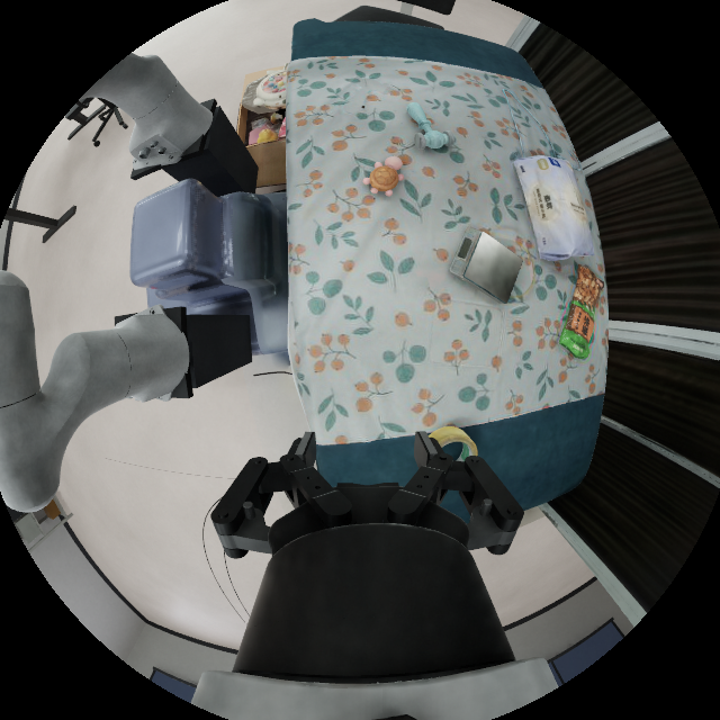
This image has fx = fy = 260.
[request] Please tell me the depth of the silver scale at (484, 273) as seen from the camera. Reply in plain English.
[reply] Measured from the camera, the silver scale at (484, 273) is 40.1 centimeters away.
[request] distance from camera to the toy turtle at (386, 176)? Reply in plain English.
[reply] The distance from the camera to the toy turtle at (386, 176) is 36.4 centimeters.
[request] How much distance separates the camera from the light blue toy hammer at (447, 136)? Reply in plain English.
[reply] The z-distance from the camera to the light blue toy hammer at (447, 136) is 34.8 centimeters.
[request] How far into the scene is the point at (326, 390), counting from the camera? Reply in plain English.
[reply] The point at (326, 390) is at a depth of 44.2 centimeters.
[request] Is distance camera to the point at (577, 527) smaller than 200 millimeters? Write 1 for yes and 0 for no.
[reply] 0
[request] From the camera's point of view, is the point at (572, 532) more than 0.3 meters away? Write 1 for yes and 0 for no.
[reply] 1
